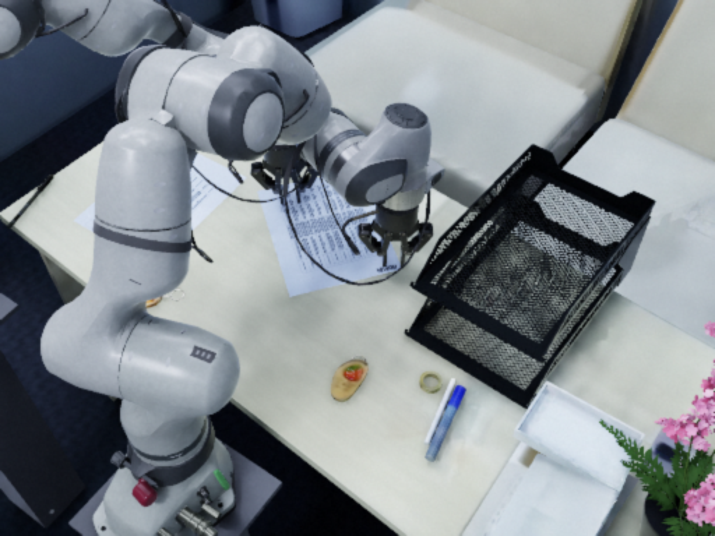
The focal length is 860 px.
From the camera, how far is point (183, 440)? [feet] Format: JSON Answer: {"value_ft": 3.8}
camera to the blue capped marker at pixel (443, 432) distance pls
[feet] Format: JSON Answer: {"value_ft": 4.5}
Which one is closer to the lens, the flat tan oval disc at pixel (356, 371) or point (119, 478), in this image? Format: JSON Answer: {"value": "point (119, 478)"}
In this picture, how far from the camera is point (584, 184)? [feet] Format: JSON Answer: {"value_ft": 5.1}
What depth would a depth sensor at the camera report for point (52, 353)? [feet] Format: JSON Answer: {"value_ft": 3.5}
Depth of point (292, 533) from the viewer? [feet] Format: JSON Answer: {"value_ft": 6.8}
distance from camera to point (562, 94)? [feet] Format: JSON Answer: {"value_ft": 8.0}
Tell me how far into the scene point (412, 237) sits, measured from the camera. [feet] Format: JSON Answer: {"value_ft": 5.2}
